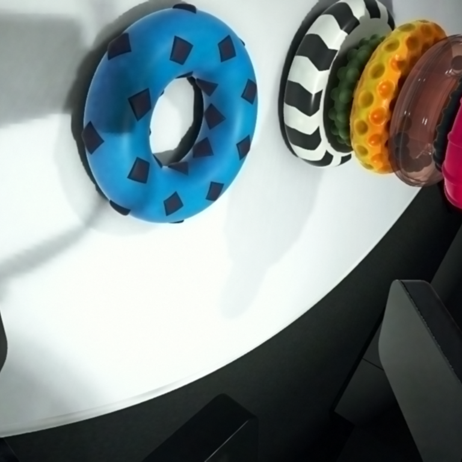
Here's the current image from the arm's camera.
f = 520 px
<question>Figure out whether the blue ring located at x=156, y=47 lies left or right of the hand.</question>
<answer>Left.</answer>
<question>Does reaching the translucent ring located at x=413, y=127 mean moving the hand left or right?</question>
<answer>Right.</answer>
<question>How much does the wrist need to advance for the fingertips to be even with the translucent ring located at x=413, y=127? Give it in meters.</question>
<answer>0.151 m.</answer>
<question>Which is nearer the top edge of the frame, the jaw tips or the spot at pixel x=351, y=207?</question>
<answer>The spot at pixel x=351, y=207.</answer>
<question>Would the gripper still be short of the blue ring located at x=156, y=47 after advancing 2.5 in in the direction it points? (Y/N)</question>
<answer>Y.</answer>
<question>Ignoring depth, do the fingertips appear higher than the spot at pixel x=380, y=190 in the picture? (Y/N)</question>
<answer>N.</answer>
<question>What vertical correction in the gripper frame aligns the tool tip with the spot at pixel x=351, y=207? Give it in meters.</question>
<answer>Down: 0.121 m.</answer>
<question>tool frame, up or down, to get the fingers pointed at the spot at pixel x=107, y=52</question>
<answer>Up.</answer>
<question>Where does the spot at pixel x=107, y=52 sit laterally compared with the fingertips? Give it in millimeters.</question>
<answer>Left: 36 mm.</answer>
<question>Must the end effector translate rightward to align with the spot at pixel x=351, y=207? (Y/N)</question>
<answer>Y.</answer>
